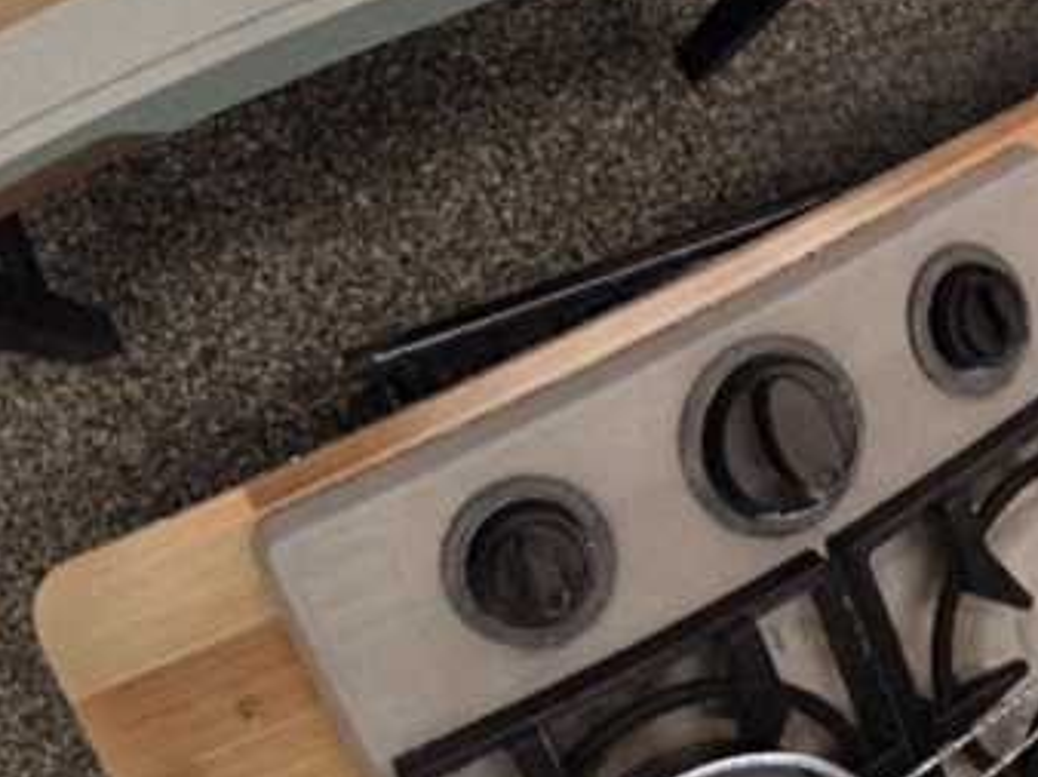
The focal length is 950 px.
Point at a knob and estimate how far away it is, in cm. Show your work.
Position in the image: (775, 416)
Endpoints: (778, 353), (778, 521)
Size in the image = 521 − 353 = 168 px
Physical size ≈ 4.6 cm
Depth = focal length × physical size / size in the image = 950 × 4.6 / 168 = 26.0 cm
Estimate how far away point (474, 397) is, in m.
0.267
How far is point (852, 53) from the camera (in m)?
0.859
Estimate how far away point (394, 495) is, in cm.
25.0
